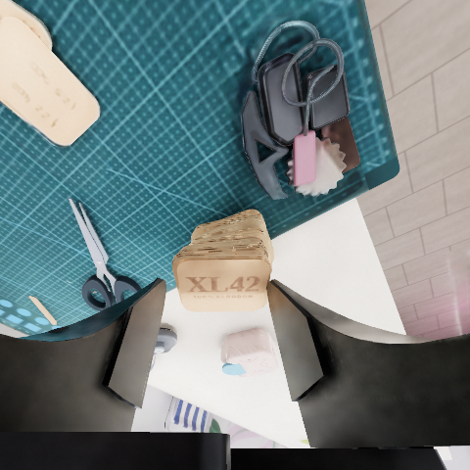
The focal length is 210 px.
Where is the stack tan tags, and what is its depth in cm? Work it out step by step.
Pixel: (240, 286)
Endpoints: (179, 285), (266, 285)
Apparent span = 266 - 179 = 87 px
Real span: about 5.9 cm
Depth = focal length * real span / apparent span = 210 * 5.9 / 87 = 14.2 cm
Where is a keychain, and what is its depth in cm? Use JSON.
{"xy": [314, 156], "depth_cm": 13.4}
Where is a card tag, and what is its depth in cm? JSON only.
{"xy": [28, 79], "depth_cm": 12.0}
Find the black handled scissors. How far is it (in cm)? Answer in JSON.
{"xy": [92, 281], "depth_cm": 21.4}
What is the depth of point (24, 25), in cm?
10.7
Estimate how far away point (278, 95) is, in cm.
11.6
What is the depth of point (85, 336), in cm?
6.2
